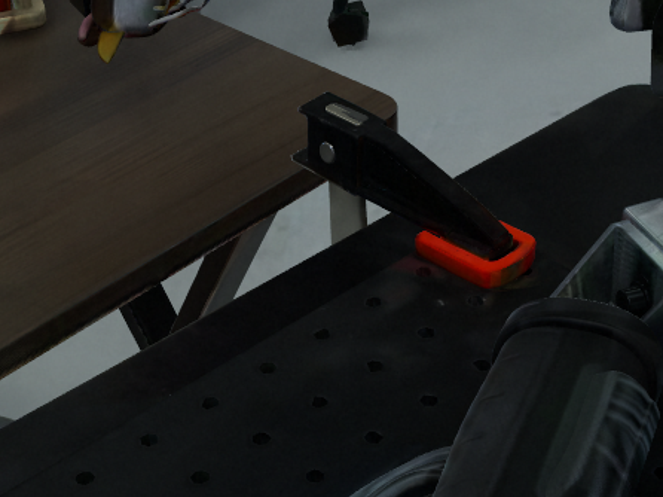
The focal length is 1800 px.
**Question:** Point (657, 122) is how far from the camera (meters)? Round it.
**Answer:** 0.74m

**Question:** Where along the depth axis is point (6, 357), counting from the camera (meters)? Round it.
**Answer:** 0.74m

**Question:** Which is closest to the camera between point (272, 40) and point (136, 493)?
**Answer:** point (136, 493)

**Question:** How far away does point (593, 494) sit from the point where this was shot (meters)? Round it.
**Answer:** 0.46m

